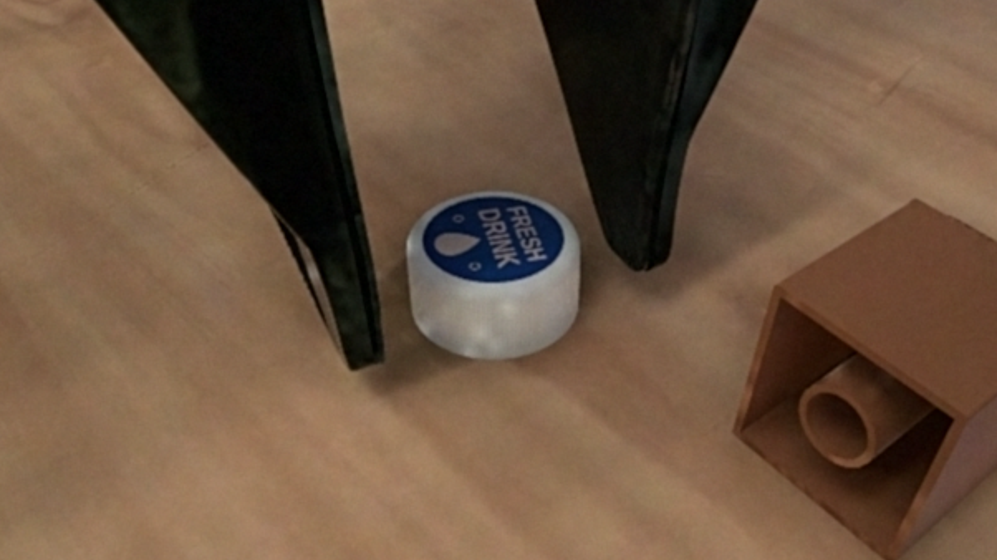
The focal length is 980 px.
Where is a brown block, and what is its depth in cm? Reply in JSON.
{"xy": [898, 429], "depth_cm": 13.9}
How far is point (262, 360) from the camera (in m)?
0.167
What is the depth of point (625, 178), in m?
0.167
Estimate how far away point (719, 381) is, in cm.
16.9
